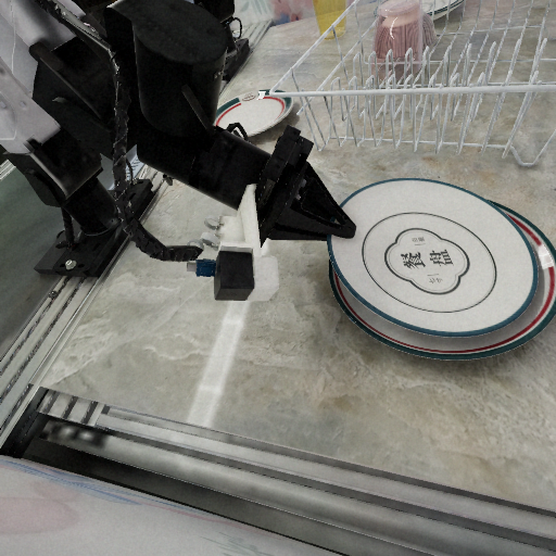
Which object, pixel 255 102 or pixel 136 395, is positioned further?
pixel 255 102

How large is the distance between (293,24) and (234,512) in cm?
115.1

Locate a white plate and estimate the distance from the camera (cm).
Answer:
(397, 273), 28.5 cm

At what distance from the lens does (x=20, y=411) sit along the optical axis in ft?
1.152

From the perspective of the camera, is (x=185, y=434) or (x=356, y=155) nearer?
(x=185, y=434)

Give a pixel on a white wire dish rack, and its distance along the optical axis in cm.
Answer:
(491,88), 28.7 cm

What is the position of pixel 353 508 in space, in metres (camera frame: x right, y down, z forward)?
(0.061, 0.186, 0.255)

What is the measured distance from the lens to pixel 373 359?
0.286 meters

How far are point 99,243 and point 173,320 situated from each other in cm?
19.5

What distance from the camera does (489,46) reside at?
564mm

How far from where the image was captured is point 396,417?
25.3 centimetres

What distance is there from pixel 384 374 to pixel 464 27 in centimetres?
73.8

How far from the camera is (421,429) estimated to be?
244mm

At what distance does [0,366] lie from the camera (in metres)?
0.399

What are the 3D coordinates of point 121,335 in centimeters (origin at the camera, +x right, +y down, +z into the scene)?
(-18.8, 6.8, 37.9)

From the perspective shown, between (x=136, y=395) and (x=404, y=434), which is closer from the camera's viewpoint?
(x=404, y=434)

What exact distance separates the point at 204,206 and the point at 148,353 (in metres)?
0.241

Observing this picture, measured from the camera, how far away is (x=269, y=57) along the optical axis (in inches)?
31.88

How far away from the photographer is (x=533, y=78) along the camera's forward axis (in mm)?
329
